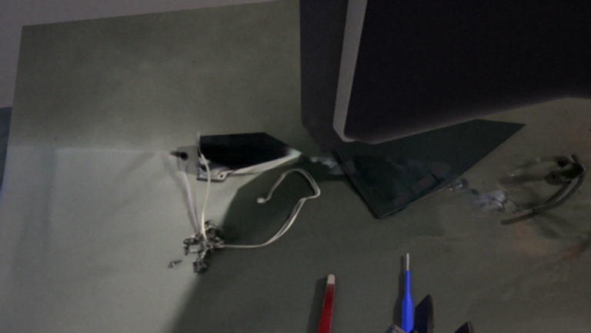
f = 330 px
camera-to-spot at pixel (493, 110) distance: 39.7 cm
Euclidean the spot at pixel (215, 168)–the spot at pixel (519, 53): 47.5 cm
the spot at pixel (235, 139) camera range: 60.8 cm
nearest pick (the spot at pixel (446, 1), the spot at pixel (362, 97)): the spot at pixel (446, 1)
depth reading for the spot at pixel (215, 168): 60.1 cm
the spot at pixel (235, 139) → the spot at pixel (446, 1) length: 41.3 cm
